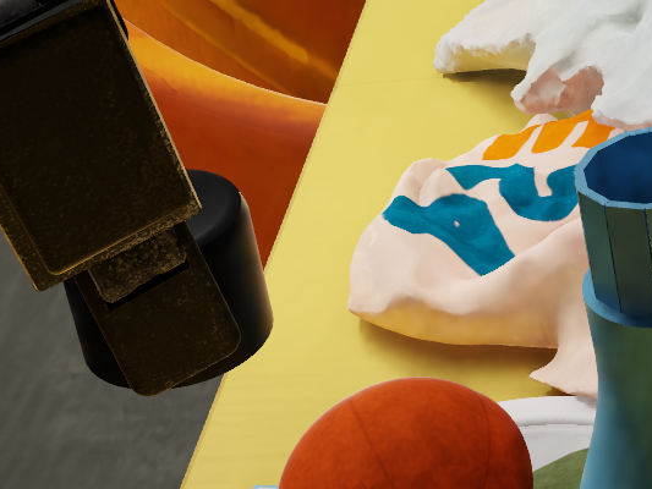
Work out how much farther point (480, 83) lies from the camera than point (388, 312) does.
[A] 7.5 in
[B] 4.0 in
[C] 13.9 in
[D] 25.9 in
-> A
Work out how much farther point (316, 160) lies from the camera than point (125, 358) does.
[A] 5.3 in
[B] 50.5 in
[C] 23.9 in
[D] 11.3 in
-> C
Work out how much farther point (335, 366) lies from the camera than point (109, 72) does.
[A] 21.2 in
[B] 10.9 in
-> A
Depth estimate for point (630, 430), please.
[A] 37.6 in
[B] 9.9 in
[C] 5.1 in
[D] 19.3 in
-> D
